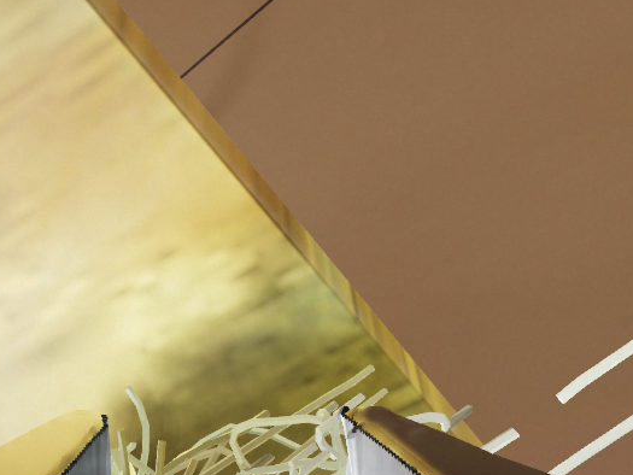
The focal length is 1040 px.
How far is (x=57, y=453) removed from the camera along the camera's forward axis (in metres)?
0.087

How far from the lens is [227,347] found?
0.896ft

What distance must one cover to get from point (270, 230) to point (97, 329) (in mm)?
54

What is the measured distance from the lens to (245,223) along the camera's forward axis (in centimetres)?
25.1

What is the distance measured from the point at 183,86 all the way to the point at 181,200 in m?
0.027

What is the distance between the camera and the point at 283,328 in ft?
0.888

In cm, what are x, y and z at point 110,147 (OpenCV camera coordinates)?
(-4.7, -2.1, 23.5)

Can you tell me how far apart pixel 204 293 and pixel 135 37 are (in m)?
0.069

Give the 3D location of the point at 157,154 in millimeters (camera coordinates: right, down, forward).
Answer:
(-37, -19, 237)

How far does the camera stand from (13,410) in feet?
0.920

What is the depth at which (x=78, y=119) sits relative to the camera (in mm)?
230

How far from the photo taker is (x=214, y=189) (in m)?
0.244

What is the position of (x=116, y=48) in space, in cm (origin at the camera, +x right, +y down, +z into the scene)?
(-4.3, -4.1, 22.1)

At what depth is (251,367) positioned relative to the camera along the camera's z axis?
278 millimetres

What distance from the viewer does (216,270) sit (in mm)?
258
